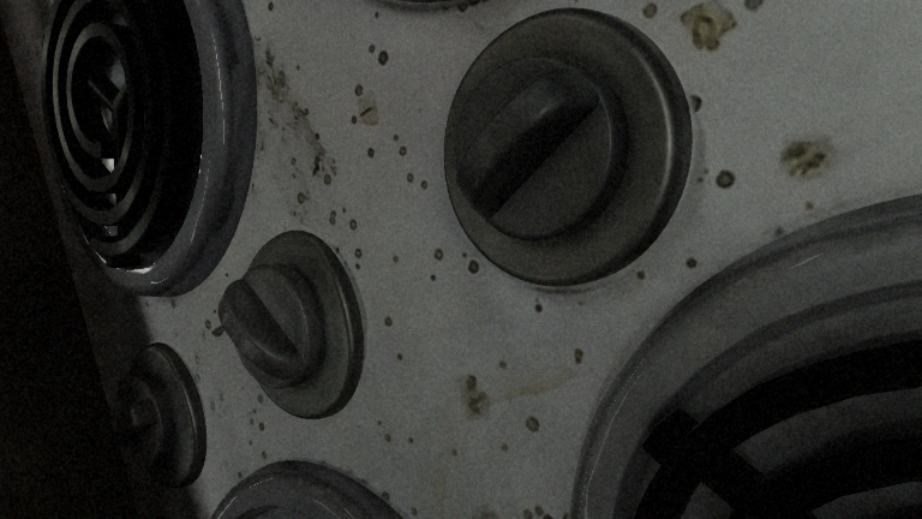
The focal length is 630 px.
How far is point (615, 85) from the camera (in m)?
0.112
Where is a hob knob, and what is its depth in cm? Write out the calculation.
Pixel: (539, 178)
Edge pixels: (542, 54), (542, 242)
Size in the image = 242 - 54 = 188 px
True size ≈ 3.4 cm
Depth = focal length * true size / size in the image = 630 * 3.4 / 188 = 11.4 cm
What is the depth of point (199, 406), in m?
0.224
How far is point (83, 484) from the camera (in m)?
0.256
